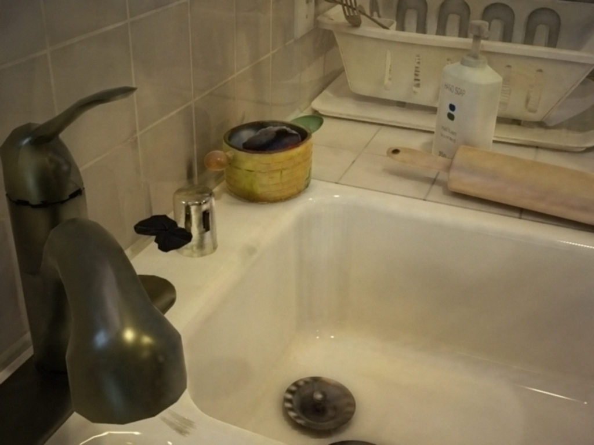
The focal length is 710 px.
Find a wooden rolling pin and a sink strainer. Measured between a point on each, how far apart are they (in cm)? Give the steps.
Wooden rolling pin: at (489, 170), depth ~ 82.7 cm
Sink strainer: at (322, 400), depth ~ 79.7 cm
Difference across the image ~ 32.4 cm
Depth difference = 82.7 - 79.7 = 3.0 cm
Total distance = sqrt(difference across the image**2 + depth difference**2) = sqrt(32.4**2 + 3.0**2) = 32.5 cm
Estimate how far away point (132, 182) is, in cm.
70.3
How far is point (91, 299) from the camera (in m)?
0.314
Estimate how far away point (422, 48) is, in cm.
104.4
